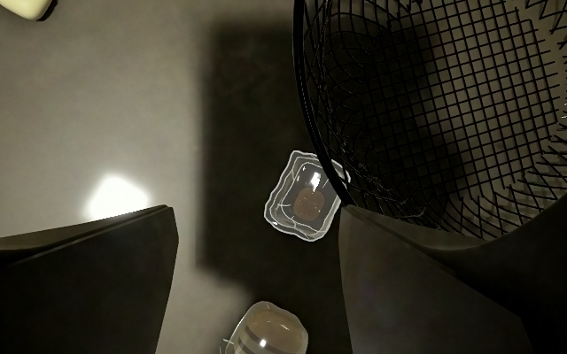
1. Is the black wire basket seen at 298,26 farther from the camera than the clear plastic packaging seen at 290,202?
no
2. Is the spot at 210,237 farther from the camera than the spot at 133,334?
yes
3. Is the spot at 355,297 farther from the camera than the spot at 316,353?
no
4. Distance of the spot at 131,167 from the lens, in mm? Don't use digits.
two hundred sixty-eight millimetres
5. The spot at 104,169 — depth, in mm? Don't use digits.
two hundred sixty-six millimetres
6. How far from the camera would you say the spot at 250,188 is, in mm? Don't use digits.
two hundred seventy-five millimetres
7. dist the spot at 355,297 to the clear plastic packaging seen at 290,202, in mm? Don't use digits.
one hundred fifty-five millimetres
